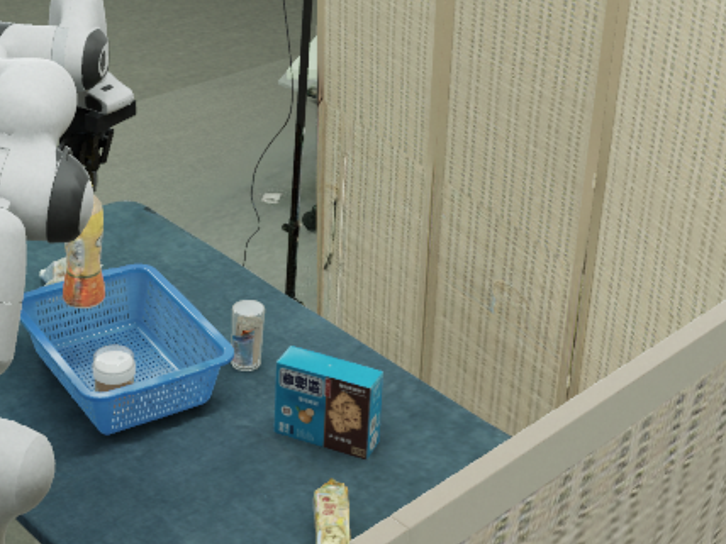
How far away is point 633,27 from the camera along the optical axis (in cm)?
257.8

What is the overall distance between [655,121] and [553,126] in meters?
0.319

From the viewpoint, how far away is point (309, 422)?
2.371 metres

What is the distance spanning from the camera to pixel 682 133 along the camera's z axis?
2.496 meters

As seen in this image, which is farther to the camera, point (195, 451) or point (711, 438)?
point (195, 451)

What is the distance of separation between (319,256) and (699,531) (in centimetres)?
274.1

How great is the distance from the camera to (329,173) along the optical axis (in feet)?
12.029

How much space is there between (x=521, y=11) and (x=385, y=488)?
1032 mm

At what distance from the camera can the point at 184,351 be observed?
2531 mm

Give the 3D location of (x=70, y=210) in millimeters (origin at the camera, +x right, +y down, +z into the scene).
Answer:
(-358, -74, 1797)

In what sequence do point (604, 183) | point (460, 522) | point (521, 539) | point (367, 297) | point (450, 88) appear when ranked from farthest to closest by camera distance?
point (367, 297) > point (450, 88) > point (604, 183) > point (521, 539) > point (460, 522)

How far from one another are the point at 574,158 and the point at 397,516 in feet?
6.848

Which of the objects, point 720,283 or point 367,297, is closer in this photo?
point 720,283

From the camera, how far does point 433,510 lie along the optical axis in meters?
0.805

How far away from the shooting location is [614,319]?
280.4 centimetres

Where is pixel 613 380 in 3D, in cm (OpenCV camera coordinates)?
(15.3, 6.6, 92.1)

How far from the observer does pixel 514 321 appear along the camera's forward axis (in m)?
3.126
